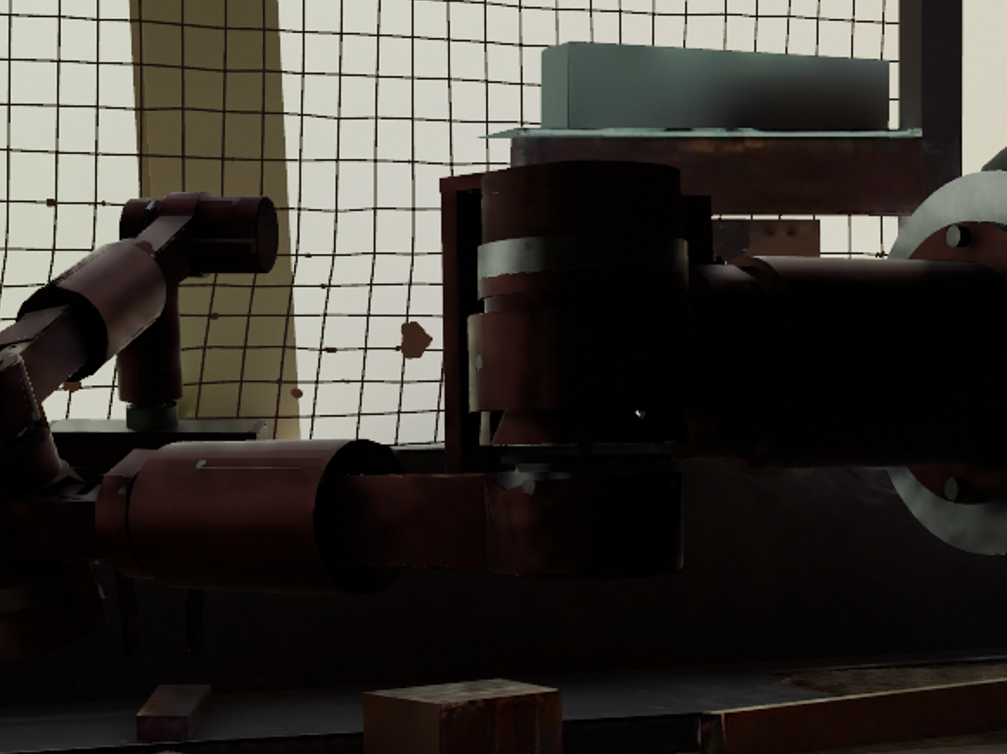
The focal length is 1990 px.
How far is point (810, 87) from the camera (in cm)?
182.9
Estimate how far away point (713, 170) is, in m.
1.774
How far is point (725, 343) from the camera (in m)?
0.821
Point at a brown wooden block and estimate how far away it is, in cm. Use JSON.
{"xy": [454, 728], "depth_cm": 125.8}
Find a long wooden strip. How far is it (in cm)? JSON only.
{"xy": [758, 728], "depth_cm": 143.3}
